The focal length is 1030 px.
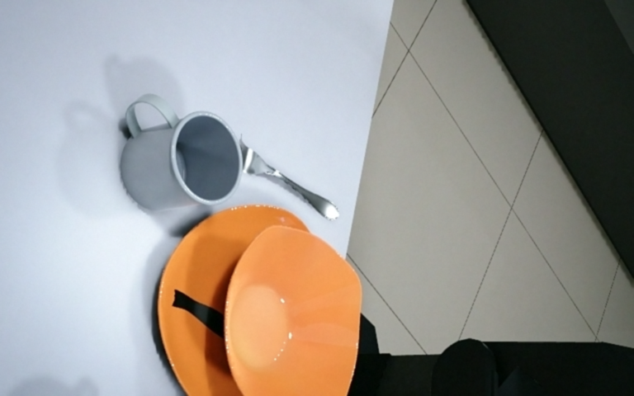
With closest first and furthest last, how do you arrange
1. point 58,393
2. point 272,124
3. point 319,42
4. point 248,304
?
point 58,393
point 248,304
point 272,124
point 319,42

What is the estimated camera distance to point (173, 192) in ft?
3.09

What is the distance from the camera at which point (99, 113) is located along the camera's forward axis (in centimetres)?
96.8

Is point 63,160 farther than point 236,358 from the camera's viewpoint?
No

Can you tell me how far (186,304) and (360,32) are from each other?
1.492ft

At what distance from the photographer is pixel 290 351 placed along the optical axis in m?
1.10

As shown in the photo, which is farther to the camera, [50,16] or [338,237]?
[338,237]

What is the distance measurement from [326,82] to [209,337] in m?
0.36

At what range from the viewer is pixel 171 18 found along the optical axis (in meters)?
1.05

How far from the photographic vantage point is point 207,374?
1017 mm

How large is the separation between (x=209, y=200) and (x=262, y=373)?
21.7cm

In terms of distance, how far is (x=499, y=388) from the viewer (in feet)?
3.73

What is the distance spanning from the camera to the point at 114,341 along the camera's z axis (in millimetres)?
950

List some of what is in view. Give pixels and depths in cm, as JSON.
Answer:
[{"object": "grey cup", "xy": [169, 158], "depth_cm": 92.6}, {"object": "silver fork", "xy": [253, 158], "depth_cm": 111.0}, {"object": "orange bowl", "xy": [281, 355], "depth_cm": 109.2}]

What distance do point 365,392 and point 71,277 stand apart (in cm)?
65.5

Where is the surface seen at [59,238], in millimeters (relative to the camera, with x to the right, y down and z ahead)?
(-230, 36, 919)

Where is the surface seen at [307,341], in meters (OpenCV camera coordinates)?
(-0.010, 0.155, 1.102)

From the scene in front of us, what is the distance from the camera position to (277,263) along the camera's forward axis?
3.520 feet
